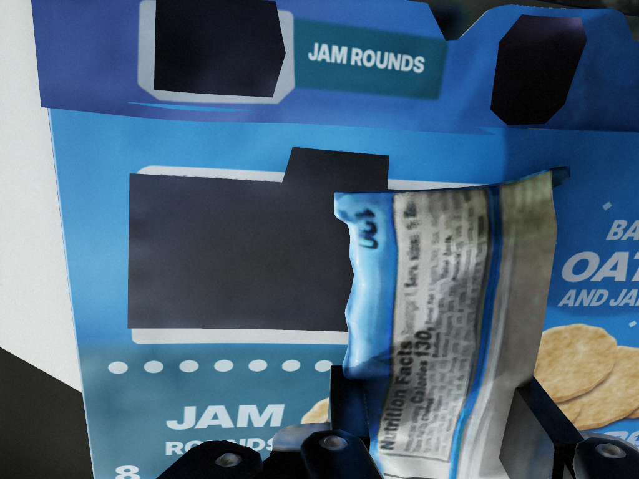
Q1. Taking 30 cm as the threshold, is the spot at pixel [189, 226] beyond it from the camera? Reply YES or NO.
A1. NO

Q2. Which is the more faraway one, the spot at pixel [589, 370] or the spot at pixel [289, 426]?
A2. the spot at pixel [589, 370]

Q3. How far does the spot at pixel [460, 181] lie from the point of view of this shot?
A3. 15.5 cm

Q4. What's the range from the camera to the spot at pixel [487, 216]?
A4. 13.6 cm

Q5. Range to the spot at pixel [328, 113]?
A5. 14.0 cm

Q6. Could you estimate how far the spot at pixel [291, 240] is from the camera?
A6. 15.9 cm

